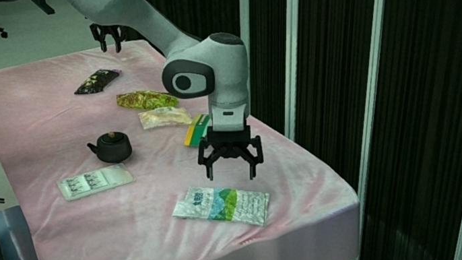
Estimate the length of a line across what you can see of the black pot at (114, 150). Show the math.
Actual size ≈ 9.6 cm
Edge pixels: (97, 155), (129, 139)
Apparent size = √((129 − 97)² + (155 − 139)²) = 36 px
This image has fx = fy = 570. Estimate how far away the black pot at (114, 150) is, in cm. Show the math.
Depth = focal length × actual size ÷ apparent size = 570 × 9.6 ÷ 36 = 152.0 cm
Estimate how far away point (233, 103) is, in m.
1.19
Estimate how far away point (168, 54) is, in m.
1.27
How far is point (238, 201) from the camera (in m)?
1.33
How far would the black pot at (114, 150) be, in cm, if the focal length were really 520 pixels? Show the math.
Depth = focal length × actual size ÷ apparent size = 520 × 9.6 ÷ 36 = 138.7 cm
